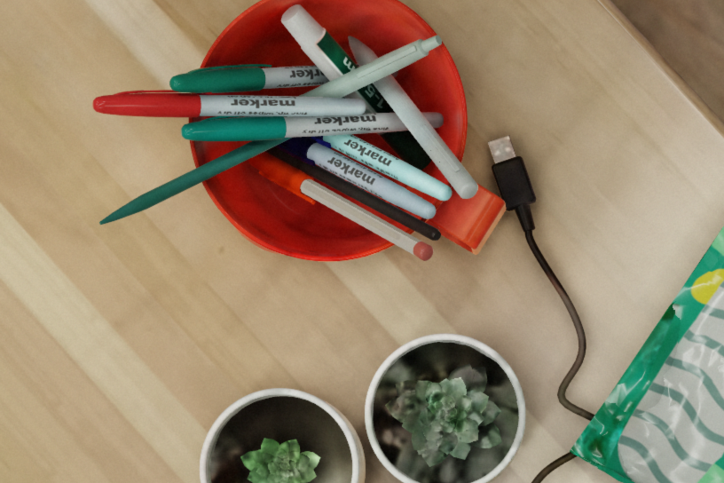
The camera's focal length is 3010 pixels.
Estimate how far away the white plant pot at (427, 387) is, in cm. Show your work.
Actual size ≈ 8.0 cm
Edges: (364, 411), (525, 411)
Size in pixels = 525 - 364 = 161 px
Depth = focal length × actual size / size in pixels = 3010 × 8.0 / 161 = 149.6 cm
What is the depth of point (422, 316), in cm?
156.8
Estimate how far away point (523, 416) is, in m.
1.50
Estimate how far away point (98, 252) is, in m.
1.58
